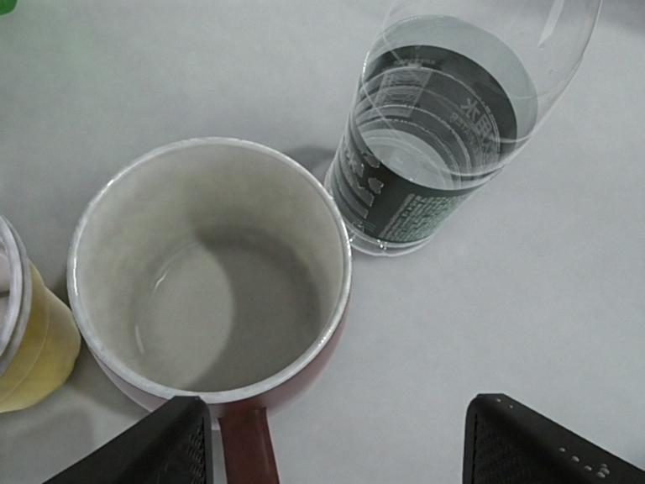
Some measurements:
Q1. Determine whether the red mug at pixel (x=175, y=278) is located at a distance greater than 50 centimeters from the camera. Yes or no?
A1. No.

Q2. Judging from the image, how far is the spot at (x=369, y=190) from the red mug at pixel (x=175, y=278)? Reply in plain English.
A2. Best guess: 9.7 centimeters.

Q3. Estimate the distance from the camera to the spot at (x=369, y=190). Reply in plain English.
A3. That's 17.9 centimeters.

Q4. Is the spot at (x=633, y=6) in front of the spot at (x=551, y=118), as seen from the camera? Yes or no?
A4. No.

